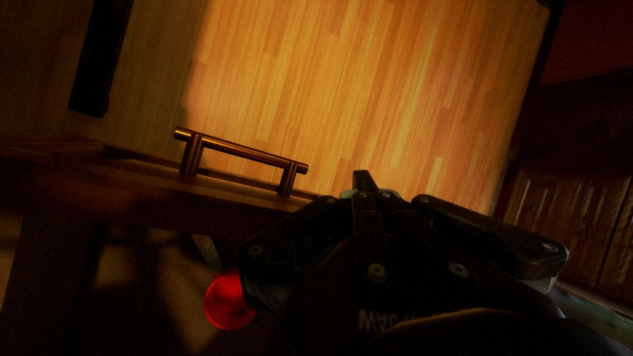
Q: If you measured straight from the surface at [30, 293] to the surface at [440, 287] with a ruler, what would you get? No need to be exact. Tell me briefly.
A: Roughly 23cm.
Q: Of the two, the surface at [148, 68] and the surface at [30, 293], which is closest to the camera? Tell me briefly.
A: Should be the surface at [30, 293].
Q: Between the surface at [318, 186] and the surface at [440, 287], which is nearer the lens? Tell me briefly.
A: The surface at [440, 287] is nearer.
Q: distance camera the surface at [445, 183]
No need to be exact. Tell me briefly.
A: Its depth is about 136cm.
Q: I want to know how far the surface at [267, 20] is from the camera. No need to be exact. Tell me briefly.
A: The surface at [267, 20] sits about 90cm away.
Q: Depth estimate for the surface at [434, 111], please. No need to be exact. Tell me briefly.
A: About 126cm.
